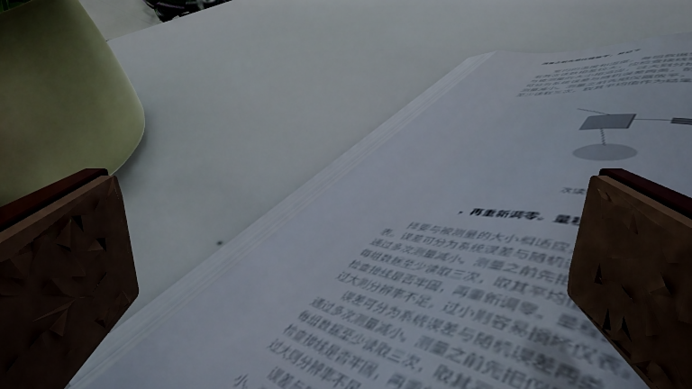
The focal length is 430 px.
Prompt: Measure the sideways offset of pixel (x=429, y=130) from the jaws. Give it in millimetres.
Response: Just about 38 millimetres to the right.

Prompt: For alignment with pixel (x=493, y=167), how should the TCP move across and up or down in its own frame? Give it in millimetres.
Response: The gripper should go 53 millimetres to the right and 13 millimetres down.

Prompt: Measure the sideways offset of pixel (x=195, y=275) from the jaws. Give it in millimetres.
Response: Just about 55 millimetres to the left.

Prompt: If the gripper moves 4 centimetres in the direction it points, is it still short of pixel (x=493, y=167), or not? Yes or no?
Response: Yes.

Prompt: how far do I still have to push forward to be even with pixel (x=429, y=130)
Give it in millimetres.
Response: Still 131 millimetres.

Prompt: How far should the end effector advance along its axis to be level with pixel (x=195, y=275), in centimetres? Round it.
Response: 7 centimetres.

